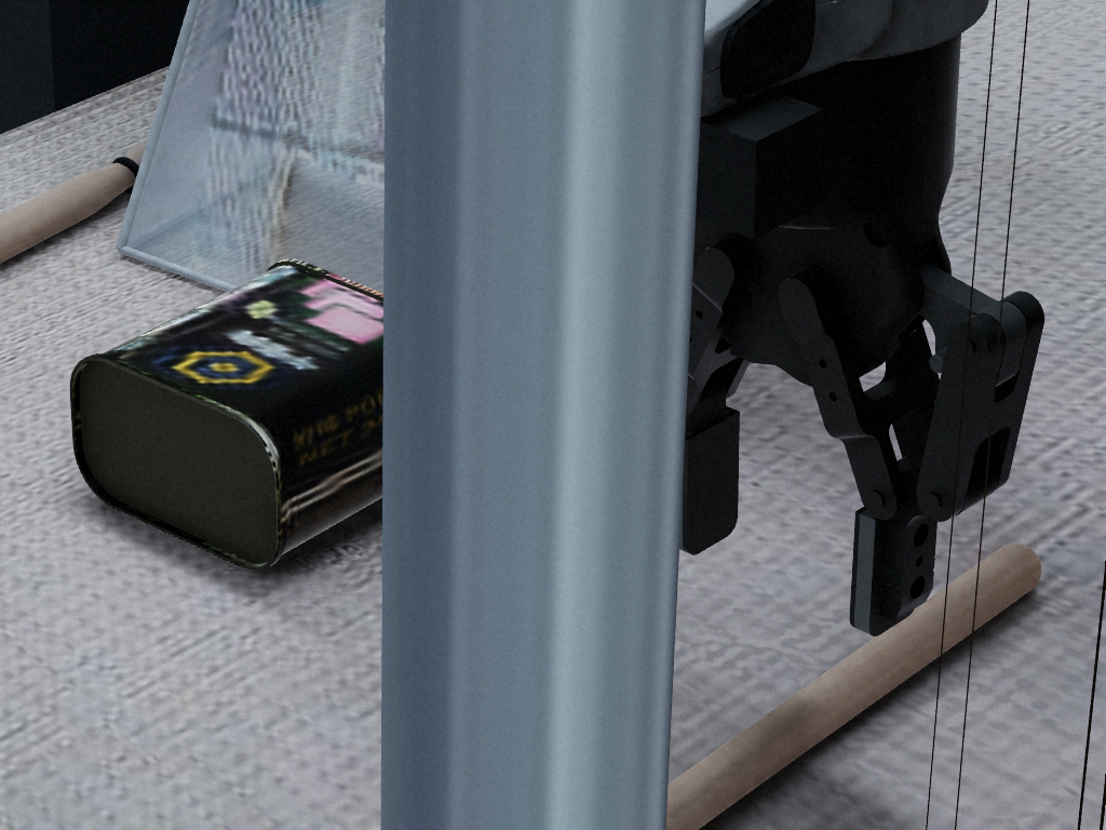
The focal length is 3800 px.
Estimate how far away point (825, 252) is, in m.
0.967
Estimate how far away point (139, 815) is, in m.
1.026
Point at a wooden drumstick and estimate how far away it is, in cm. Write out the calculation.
Location: (73, 203)
Opposite edges: (62, 182), (82, 220)
Apparent size = sqrt((82 - 62)^2 + (220 - 182)^2) = 43 px
Physical size: about 1.5 cm
Depth = focal length * physical size / apparent size = 3800 * 1.5 / 43 = 132.6 cm
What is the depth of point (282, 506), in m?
1.116
